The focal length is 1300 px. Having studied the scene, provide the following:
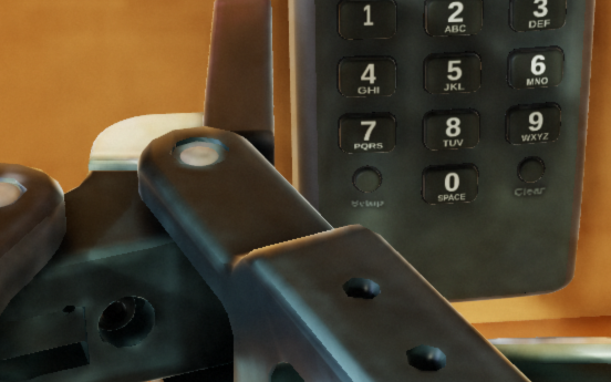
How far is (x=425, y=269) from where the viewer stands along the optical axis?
0.216m

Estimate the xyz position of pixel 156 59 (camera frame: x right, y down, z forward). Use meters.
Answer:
(-0.025, -0.022, 0.220)

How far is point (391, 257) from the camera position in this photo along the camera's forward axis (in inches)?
4.00

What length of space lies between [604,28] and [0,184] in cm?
13.8

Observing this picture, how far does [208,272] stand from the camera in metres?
0.111

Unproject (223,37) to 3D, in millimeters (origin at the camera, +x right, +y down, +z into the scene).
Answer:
(-10, -18, 150)

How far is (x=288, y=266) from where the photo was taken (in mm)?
100

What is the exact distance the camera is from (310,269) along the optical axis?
10.0 centimetres

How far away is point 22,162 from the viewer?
225 mm

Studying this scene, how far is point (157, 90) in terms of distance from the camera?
0.222 metres

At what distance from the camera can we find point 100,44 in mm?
218

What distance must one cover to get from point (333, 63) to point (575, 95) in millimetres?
39

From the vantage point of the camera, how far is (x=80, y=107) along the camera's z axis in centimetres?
22.2

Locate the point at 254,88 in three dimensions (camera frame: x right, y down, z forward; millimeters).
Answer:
(-6, -11, 140)
